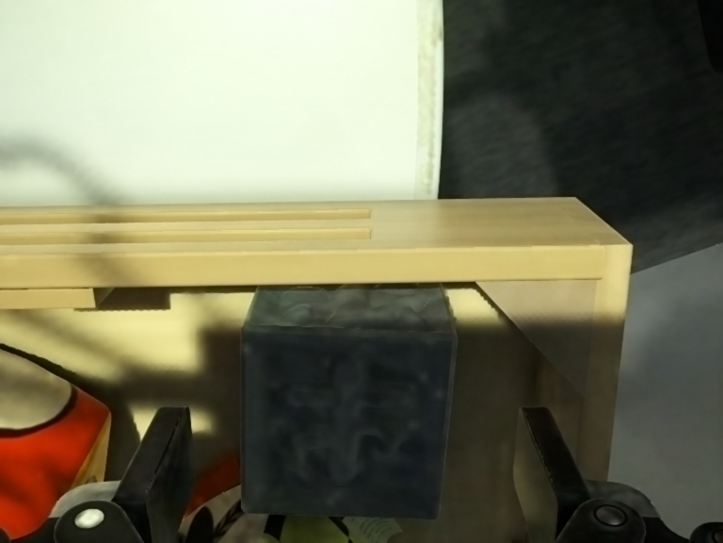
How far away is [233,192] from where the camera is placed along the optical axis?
22.4 cm

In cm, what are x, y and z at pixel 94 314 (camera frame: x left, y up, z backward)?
(8.6, -1.4, -23.3)

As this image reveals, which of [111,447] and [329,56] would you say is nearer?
[329,56]

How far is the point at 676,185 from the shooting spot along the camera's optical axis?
1.307 meters

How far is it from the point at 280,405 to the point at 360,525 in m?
0.087

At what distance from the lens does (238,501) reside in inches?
8.91

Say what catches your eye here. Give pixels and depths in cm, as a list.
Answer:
- dark grey block (317, 429): 18.8 cm

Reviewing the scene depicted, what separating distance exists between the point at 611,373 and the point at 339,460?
0.074m

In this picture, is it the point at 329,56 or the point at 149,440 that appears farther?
the point at 329,56

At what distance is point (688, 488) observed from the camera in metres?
0.826

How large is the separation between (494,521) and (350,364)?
0.376 ft

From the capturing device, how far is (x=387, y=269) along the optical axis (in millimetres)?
177

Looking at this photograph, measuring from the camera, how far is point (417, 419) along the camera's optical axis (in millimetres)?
188

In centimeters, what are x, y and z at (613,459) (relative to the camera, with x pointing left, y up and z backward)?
(-31.8, -23.7, -91.7)

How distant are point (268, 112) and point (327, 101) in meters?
0.018

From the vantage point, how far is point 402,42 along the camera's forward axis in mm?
209

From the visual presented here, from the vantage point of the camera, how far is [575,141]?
50.45 inches

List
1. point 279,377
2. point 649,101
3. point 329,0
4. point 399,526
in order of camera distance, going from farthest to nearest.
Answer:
point 649,101
point 399,526
point 329,0
point 279,377
